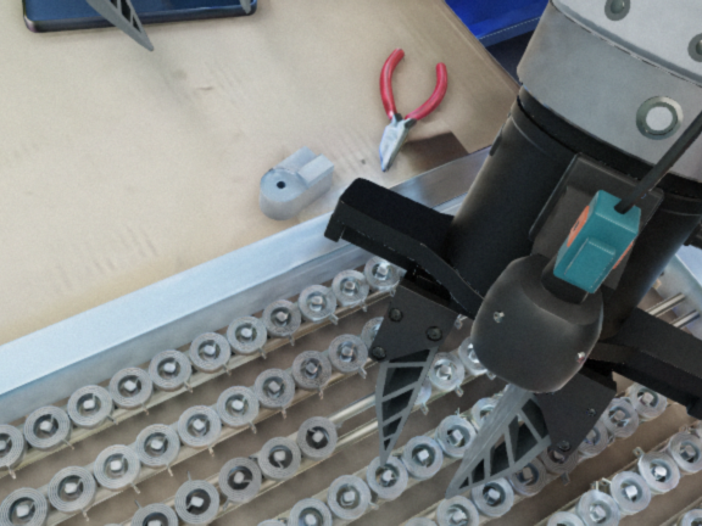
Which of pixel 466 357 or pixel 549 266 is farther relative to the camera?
pixel 466 357

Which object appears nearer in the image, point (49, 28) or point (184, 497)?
point (184, 497)

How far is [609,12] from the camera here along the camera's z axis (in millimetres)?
187

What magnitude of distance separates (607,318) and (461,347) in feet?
0.64

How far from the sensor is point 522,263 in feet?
0.63

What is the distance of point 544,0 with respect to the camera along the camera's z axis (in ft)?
3.17

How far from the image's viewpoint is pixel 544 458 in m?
0.39

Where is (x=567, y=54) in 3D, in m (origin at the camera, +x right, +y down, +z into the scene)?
(0.058, -0.056, 0.201)

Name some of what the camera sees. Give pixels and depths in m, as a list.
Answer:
- silver metal spiral spring (90,409): 0.379 m
- grey metal block (291,197): 0.464 m

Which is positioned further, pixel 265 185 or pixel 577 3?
pixel 265 185

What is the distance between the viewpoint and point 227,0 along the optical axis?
1.833ft

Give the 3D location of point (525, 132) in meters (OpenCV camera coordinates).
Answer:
(0.051, -0.038, 0.219)

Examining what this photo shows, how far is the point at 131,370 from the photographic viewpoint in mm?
391

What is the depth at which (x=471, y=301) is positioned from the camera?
9.26 inches

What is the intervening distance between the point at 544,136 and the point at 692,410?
0.357 feet

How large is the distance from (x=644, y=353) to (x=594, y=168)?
73 mm

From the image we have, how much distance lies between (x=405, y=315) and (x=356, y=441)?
15.8 cm

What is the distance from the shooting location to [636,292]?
22.8 centimetres
